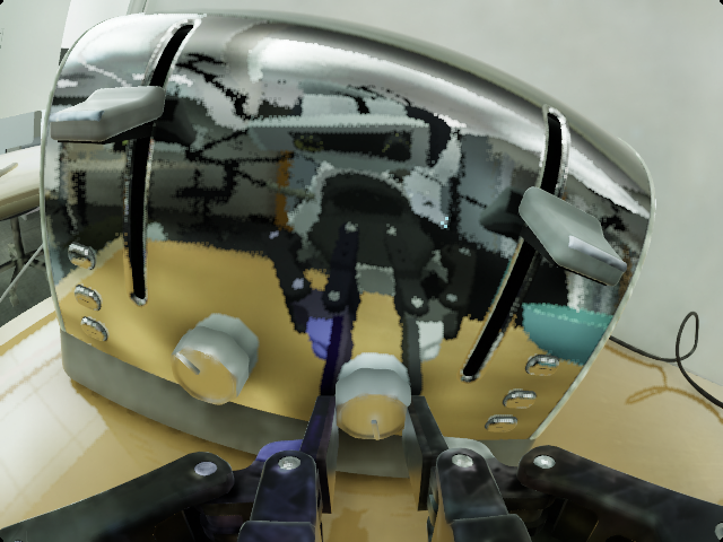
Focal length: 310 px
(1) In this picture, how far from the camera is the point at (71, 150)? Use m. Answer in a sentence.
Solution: The camera is separated from the point at (71, 150) by 0.068 metres.
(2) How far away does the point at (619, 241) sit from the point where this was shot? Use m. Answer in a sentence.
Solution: From the viewpoint of this photo, the point at (619, 241) is 0.084 metres away.
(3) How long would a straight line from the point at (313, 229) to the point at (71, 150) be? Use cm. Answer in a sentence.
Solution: A straight line from the point at (313, 229) to the point at (71, 150) would be 9.5 centimetres long.
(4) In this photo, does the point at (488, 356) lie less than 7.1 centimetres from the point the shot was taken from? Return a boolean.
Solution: False
